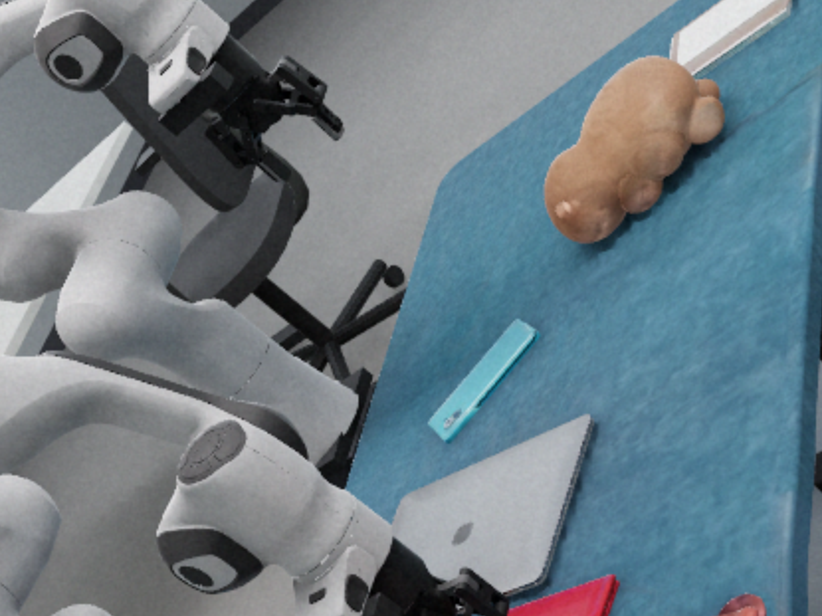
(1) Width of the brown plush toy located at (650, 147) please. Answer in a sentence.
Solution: The estimated width of the brown plush toy located at (650, 147) is 0.4 feet.
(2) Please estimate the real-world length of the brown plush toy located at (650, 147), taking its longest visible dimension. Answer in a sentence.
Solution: The span of the brown plush toy located at (650, 147) along its longest direction is 0.7 feet.
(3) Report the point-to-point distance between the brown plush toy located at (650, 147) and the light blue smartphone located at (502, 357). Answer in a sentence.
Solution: As the crow flies, the brown plush toy located at (650, 147) to the light blue smartphone located at (502, 357) is 1.0 feet.
